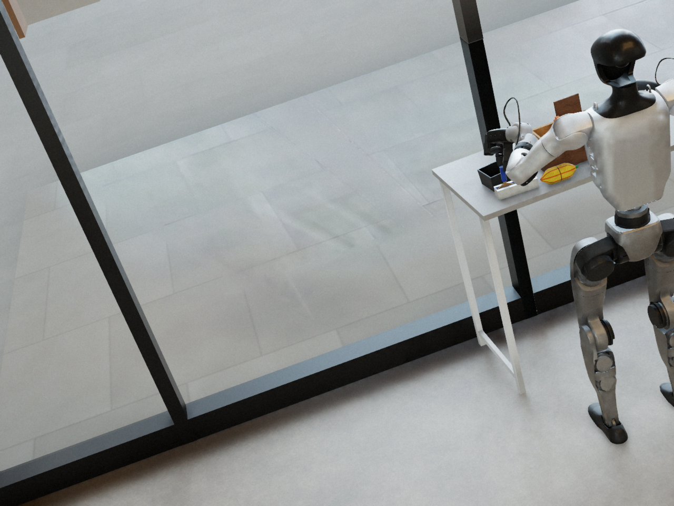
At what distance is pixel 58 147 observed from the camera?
2.907 m

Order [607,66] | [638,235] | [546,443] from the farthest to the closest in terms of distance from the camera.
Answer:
1. [546,443]
2. [638,235]
3. [607,66]

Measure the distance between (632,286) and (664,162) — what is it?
117.5cm

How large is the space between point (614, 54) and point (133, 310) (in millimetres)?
1756

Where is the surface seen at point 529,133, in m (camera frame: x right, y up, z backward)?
(0.547, 0.339, -2.716)

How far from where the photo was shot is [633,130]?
2431 mm

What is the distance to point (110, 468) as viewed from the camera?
3.493m

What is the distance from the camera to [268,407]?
3.523 metres

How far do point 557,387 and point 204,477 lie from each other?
4.114 feet

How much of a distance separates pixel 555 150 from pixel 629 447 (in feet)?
3.341

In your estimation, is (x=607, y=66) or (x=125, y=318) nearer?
(x=607, y=66)

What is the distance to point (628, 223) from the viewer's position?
8.533ft

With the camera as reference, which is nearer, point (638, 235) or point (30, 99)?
point (638, 235)

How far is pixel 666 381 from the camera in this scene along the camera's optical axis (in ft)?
10.253

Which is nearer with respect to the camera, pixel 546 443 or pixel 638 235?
pixel 638 235

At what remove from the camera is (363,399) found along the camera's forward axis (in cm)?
345.6

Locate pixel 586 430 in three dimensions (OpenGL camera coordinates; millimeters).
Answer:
(789, -563, -3035)

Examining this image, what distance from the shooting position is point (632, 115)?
2417 mm

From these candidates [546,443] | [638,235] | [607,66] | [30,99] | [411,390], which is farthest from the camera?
[411,390]

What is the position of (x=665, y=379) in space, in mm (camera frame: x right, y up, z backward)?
(1073, -412, -3134)

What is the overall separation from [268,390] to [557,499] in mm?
1137

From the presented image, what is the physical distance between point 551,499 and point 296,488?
83.4 centimetres

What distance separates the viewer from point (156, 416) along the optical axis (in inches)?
139.11
